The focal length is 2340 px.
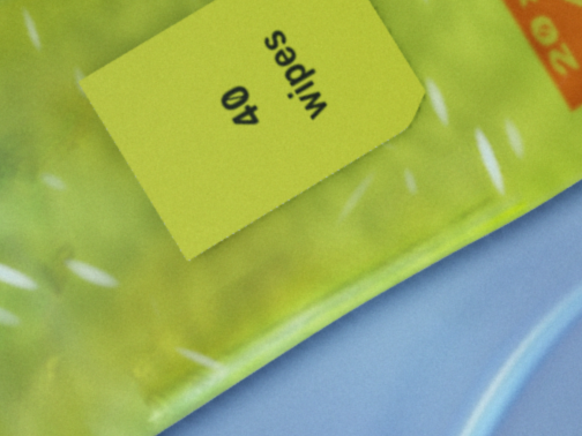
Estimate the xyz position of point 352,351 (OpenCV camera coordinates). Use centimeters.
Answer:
(1.9, 4.0, 70.6)

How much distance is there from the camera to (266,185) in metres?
0.687

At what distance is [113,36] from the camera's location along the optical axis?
0.693 m

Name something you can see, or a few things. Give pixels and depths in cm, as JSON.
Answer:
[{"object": "yellow wet wipe packet", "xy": [530, 102], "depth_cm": 69.5}]

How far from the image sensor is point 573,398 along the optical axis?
0.709m

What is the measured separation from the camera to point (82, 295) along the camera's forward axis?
68.4 cm

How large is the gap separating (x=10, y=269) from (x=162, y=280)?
4.5 cm

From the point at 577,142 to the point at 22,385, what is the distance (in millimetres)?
179

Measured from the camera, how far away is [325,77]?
2.267ft

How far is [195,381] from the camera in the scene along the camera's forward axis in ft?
2.250

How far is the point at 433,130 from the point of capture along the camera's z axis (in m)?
0.692

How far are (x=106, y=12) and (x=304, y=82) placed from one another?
62 millimetres

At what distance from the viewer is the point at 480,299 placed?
71.1cm

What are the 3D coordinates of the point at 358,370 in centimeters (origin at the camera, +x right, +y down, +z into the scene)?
(2.0, 4.6, 70.5)

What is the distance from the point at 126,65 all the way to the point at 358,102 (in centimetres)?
6.9
